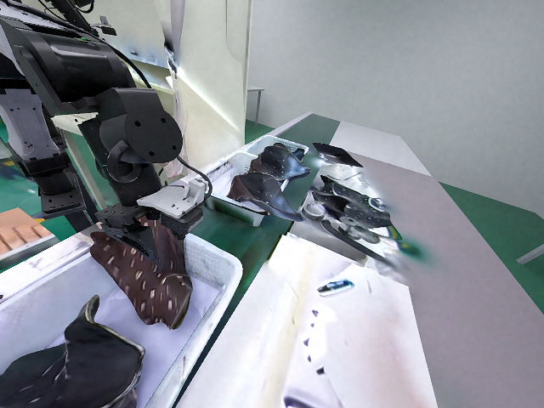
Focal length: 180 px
Q: Compute the norm of the vector from the spot at pixel (53, 40) to the spot at pixel (28, 340). Give it in cm.
A: around 45.1 cm
Q: Looking at this photo, what's the depth of the spot at pixel (270, 167)? Give it in cm.
A: around 82.8 cm
Q: Where along the depth axis is the spot at pixel (53, 40), counting from the camera? Give it in cm.
A: around 16.8 cm
Q: Is the spot at pixel (159, 341) located more distant from the camera compared to the spot at pixel (76, 393)?
A: yes
Q: the depth at the spot at pixel (65, 165)? Give it in cm.
A: around 48.5 cm
